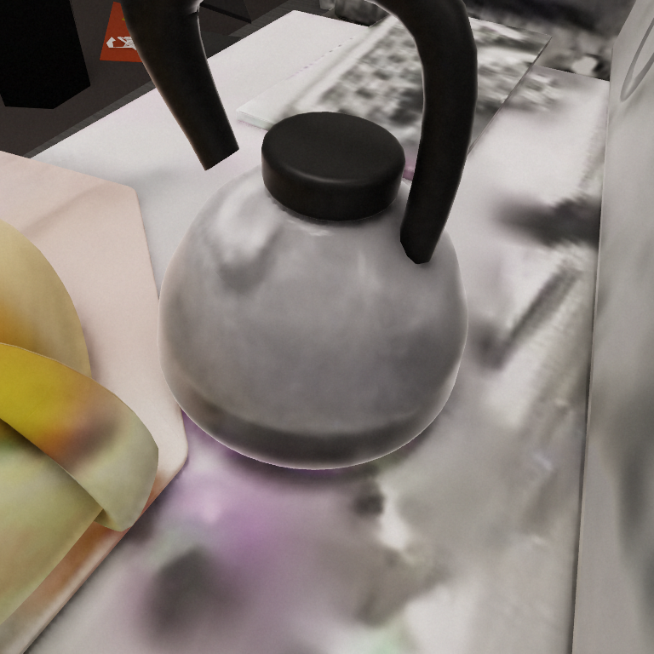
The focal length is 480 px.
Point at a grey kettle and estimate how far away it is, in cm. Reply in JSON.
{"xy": [352, 341], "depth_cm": 13.5}
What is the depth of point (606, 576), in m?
0.138
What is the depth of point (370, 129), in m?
0.144
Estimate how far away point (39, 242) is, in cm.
25.2
